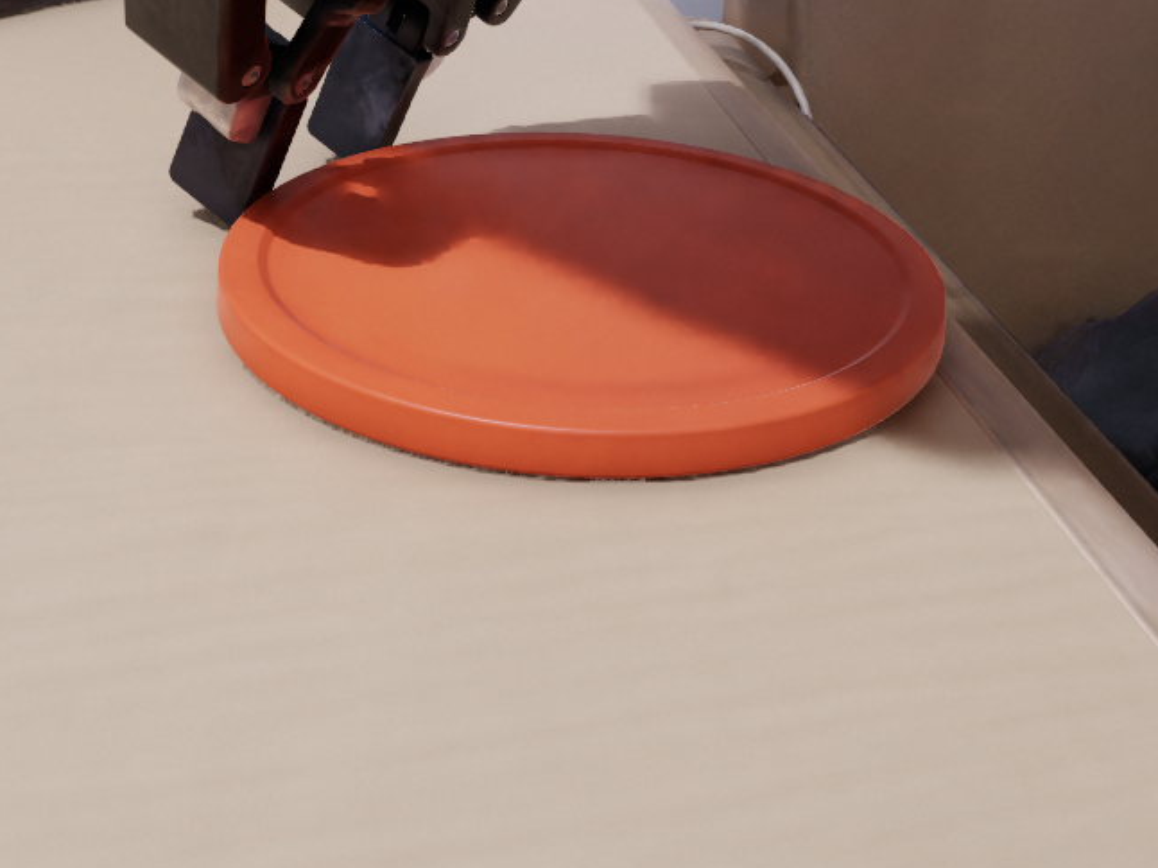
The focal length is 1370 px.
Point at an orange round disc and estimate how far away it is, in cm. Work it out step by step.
Position in the image: (691, 312)
Opposite edges: (216, 285), (946, 324)
Size in pixels = √((946 − 216)² + (324 − 285)²) = 731 px
Physical size ≈ 14.8 cm
Depth = focal length × physical size ÷ size in pixels = 1370 × 14.8 ÷ 731 = 27.7 cm
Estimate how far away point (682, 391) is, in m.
0.254
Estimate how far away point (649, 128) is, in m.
0.419
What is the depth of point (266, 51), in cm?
27.4
